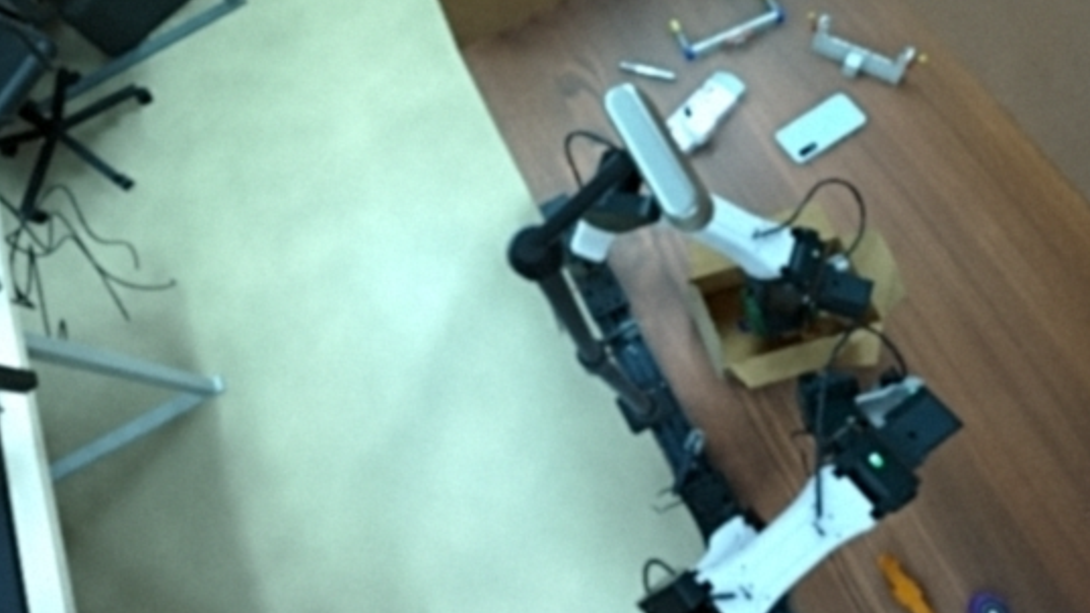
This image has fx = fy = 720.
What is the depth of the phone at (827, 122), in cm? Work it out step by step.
Real span ≈ 14.9 cm
Opposite edges: (785, 150), (854, 106)
Apparent span = √((854 − 785)² + (150 − 106)²) = 82 px
Depth = focal length × real span ÷ apparent span = 720 × 14.9 ÷ 82 = 130.8 cm
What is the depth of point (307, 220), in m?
2.327
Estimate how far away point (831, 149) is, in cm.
129.7
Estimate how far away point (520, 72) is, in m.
1.482
